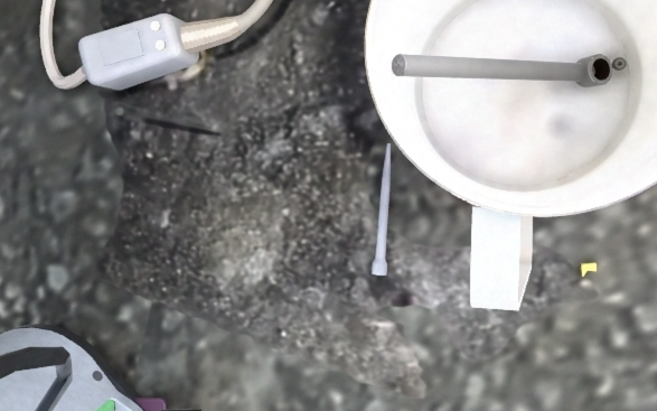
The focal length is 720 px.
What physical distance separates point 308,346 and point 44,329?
19.9 centimetres

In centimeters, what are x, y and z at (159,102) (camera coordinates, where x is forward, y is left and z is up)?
(52.3, 12.6, 7.7)

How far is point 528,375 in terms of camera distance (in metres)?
0.48

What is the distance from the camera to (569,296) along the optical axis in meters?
0.47

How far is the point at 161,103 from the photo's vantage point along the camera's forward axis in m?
0.52

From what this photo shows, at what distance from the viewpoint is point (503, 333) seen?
48.0 centimetres

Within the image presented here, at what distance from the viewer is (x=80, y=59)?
0.54m

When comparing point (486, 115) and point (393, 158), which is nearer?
point (486, 115)

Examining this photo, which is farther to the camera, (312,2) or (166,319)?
(166,319)

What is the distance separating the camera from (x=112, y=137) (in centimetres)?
53.2

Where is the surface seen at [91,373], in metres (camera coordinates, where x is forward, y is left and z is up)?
(0.507, 0.171, -0.121)

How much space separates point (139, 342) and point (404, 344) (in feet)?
0.65

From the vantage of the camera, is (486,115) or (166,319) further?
(166,319)

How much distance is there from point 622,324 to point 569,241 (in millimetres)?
59

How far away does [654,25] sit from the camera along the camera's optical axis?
361 millimetres

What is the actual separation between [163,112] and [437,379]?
0.27 meters

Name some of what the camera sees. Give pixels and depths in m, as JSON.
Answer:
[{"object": "white cable", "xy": [160, 36], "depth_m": 0.472}, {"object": "grey rod", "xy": [476, 67], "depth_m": 0.347}, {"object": "thin white tapered rod", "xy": [379, 265], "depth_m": 0.484}]

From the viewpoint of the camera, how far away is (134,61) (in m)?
0.48
